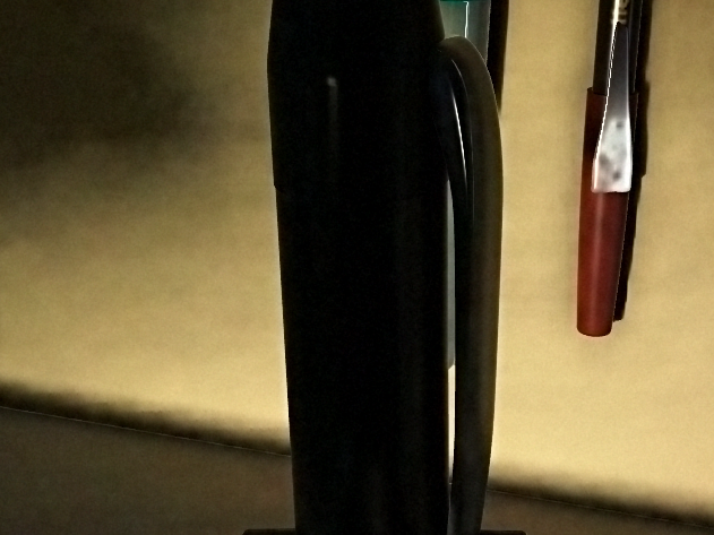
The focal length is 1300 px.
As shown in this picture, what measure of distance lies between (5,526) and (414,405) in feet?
0.77

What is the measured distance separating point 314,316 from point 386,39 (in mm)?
19

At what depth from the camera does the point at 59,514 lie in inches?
12.04

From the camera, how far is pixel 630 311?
30.1 centimetres

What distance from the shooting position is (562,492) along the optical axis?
12.65 inches

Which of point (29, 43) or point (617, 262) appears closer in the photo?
point (617, 262)

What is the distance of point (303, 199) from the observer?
8.4cm

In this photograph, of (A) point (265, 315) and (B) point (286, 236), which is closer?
(B) point (286, 236)

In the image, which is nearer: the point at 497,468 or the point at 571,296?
the point at 571,296

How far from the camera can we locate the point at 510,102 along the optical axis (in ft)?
0.96

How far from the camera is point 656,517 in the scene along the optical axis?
0.32m

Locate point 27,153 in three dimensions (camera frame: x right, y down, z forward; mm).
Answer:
(-83, -29, 327)

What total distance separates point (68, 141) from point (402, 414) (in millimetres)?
249

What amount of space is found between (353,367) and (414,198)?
0.040 feet

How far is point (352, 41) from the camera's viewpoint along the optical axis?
0.08m

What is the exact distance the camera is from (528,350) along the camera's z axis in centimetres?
31.1

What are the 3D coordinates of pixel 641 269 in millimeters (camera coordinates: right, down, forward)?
(64, 1, 297)

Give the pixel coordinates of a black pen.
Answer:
(357, 212)
